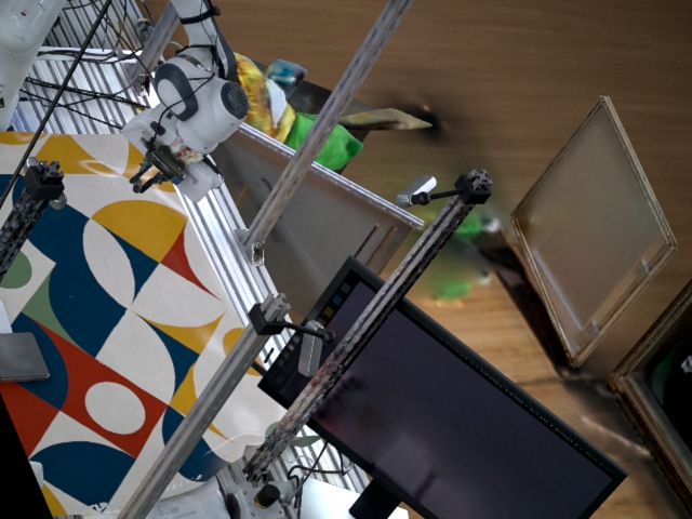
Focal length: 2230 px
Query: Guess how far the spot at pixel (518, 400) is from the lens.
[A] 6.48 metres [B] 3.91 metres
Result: [B]
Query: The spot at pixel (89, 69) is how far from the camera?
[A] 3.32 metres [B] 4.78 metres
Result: [B]
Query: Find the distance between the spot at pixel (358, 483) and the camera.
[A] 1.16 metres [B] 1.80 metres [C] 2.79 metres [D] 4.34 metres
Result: [D]
